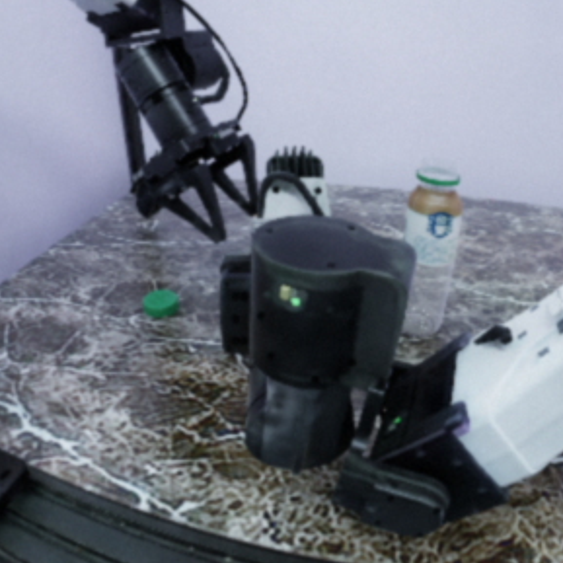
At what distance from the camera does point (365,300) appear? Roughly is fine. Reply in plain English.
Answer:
17 cm from the camera.
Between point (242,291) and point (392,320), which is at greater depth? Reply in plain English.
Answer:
Point (242,291), by depth.
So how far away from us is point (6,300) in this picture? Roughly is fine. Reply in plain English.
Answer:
Roughly 47 cm from the viewpoint.
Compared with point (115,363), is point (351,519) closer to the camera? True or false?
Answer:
True.
